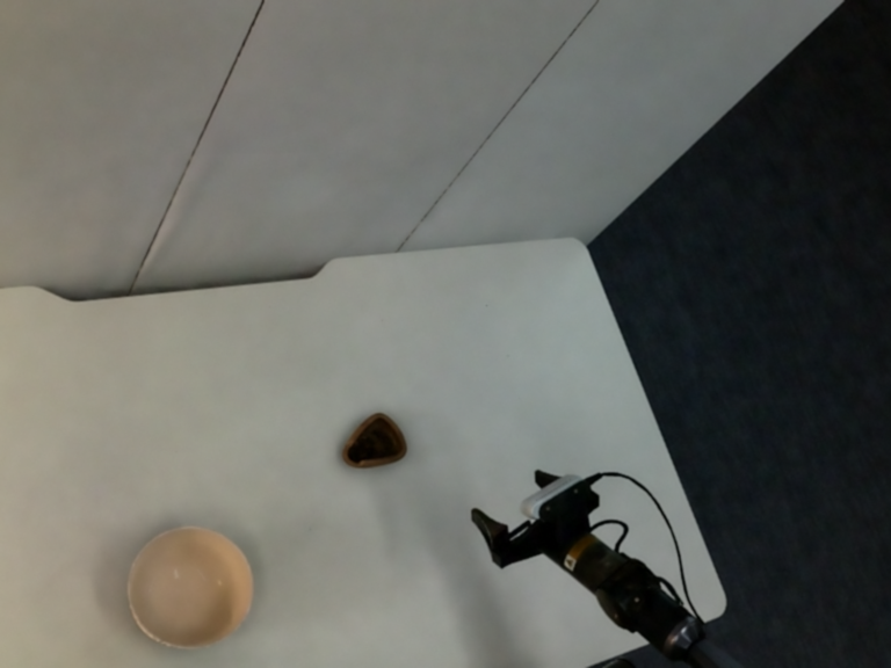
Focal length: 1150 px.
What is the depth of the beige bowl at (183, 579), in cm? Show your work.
Actual size ≈ 14.5 cm
Opposite edges: (127, 587), (254, 587)
Size in the image = 254 - 127 = 127 px
Depth = focal length · actual size / size in the image = 1150 · 14.5 / 127 = 131.3 cm
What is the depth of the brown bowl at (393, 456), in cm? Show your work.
Actual size ≈ 8.9 cm
Opposite edges: (355, 467), (397, 425)
Size in the image = √((397 - 355)² + (467 - 425)²) = 59 px
Depth = focal length · actual size / size in the image = 1150 · 8.9 / 59 = 173.5 cm
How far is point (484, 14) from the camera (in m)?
1.312
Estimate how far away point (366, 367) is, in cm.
171.5
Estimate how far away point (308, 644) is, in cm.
149.2
